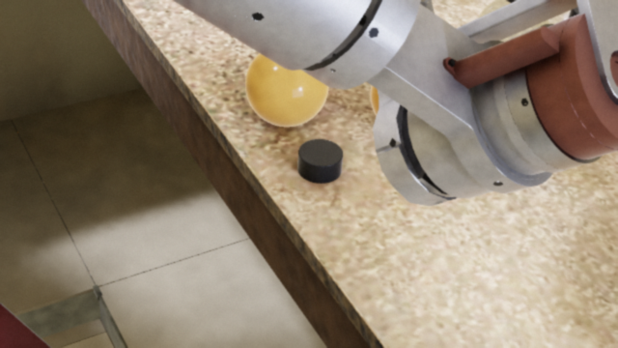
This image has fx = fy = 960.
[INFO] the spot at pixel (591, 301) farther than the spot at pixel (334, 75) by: 31.9 cm
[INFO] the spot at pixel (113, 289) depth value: 182.7 cm
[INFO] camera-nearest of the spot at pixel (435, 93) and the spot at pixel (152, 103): the spot at pixel (435, 93)
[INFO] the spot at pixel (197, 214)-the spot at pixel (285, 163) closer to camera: the spot at pixel (285, 163)
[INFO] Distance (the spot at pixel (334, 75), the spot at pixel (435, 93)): 6.0 cm
